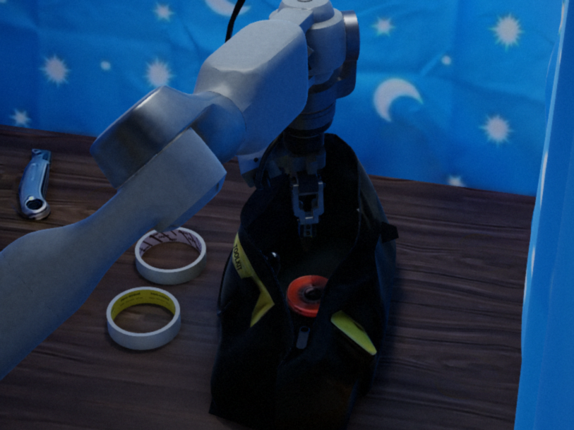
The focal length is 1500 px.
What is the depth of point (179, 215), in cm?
137.4
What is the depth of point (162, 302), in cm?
198.4
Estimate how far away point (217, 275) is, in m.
2.040
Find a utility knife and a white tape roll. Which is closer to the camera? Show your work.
Utility knife: pixel (33, 207), depth ≈ 212.1 cm
White tape roll: pixel (143, 338), depth ≈ 191.1 cm
Depths: 191.1 < 212.1
Closer: white tape roll
